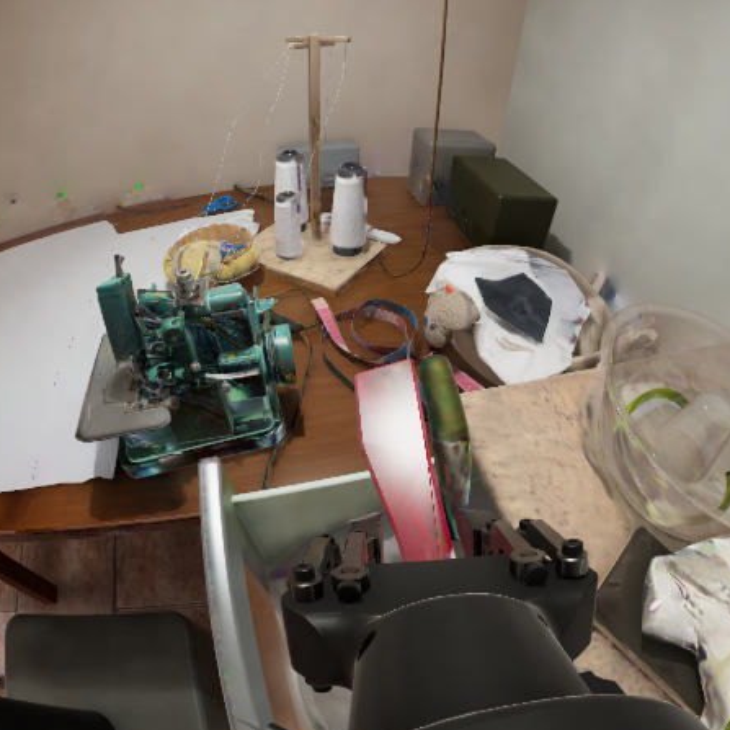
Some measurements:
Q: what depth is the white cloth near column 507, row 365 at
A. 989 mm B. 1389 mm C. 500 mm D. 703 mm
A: C.
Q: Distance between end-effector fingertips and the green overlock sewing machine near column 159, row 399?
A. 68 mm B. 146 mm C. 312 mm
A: C.
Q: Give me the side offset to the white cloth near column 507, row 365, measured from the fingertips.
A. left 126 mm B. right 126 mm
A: B.
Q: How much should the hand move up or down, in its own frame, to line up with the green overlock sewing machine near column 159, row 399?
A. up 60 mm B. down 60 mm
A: A.
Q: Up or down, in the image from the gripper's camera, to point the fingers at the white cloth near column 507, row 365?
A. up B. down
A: A.
